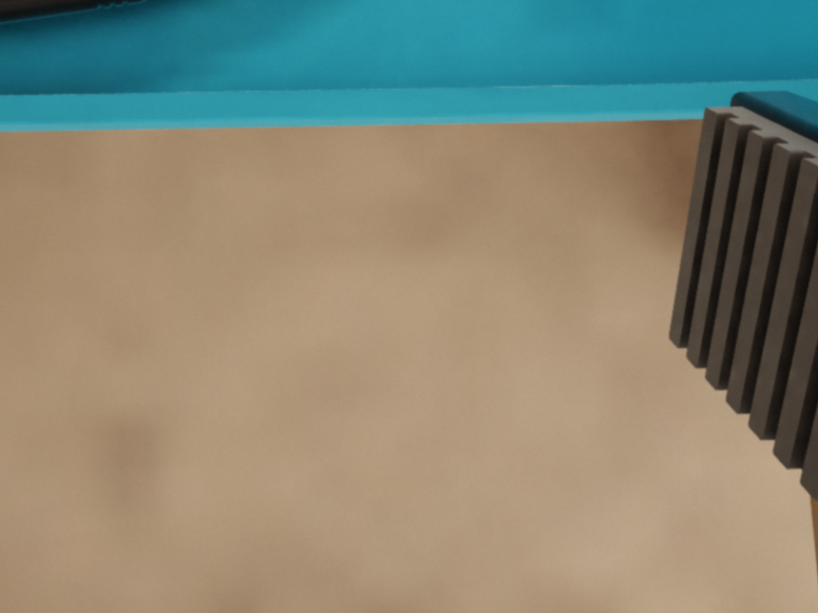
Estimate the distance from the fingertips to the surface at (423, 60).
122 millimeters in a straight line.
